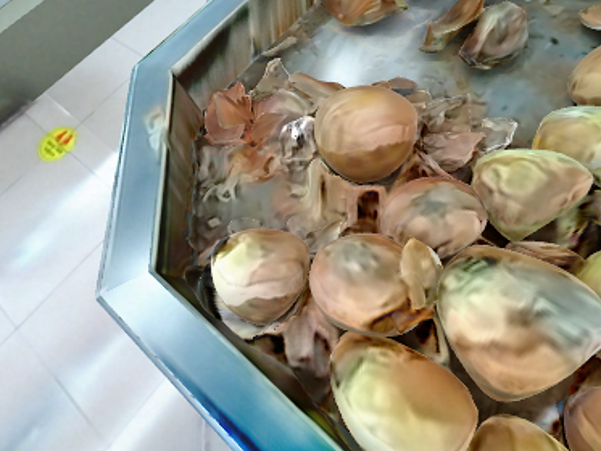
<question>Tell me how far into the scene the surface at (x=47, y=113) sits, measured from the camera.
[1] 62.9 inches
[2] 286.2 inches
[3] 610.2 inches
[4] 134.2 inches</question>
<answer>1</answer>
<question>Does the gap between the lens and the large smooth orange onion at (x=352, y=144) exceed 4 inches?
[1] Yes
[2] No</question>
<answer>1</answer>
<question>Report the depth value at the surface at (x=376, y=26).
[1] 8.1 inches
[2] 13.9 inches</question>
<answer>2</answer>
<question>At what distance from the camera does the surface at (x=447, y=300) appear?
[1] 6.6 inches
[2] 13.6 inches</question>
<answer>1</answer>
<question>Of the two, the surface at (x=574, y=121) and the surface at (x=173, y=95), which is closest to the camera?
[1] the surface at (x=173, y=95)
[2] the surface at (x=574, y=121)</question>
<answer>2</answer>
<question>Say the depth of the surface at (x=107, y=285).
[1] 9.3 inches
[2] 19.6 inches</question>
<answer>1</answer>
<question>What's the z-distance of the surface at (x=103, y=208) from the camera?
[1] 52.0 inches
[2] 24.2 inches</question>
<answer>1</answer>
